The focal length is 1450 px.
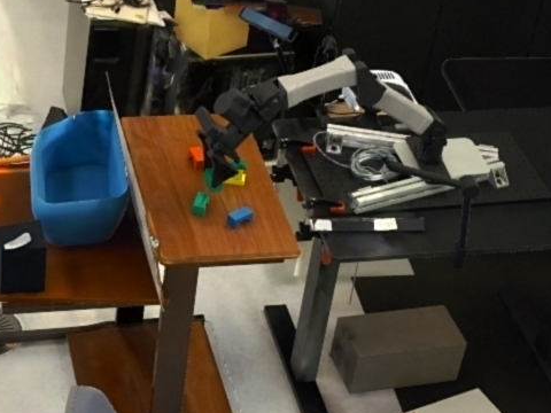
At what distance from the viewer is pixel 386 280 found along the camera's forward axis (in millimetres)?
4634

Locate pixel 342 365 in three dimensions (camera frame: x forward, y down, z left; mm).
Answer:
(4224, 463, -195)

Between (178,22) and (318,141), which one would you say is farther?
(178,22)

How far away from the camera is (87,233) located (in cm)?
356.6

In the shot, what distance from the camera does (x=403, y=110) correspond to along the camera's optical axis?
363.1cm

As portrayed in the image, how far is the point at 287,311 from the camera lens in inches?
173.23

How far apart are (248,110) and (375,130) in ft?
2.13

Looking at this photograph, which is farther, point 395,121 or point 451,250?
point 395,121

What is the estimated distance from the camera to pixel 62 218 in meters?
3.48

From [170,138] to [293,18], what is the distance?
49.48 inches

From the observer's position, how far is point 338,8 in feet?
16.52

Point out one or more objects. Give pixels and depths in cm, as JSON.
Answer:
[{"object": "computer tower", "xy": [131, 33], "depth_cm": 469.1}, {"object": "carton", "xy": [373, 343], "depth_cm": 415.7}, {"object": "black box", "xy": [22, 262], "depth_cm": 338.1}]

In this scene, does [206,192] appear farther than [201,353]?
No

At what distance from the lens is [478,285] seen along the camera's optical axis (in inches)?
184.18

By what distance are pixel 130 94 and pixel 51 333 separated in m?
1.02

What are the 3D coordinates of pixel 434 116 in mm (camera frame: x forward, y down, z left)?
(3716, -228, -402)

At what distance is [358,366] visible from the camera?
413.1cm

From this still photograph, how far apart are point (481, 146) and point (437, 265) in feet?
2.94
